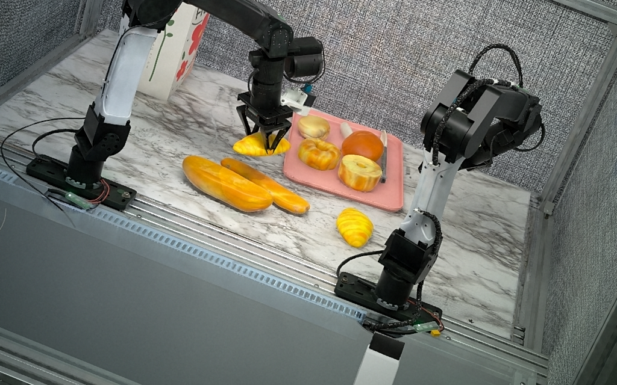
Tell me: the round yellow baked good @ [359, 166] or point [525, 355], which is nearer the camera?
Point [525, 355] is in front.

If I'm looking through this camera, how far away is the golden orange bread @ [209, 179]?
Looks like 230 centimeters.

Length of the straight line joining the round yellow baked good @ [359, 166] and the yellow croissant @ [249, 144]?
Best guess: 33 centimeters.

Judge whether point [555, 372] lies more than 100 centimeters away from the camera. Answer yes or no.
Yes.

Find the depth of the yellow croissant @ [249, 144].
230 centimeters, roughly.

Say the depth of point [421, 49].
281 centimeters.

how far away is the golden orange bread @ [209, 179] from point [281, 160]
Roughly 30 centimeters.

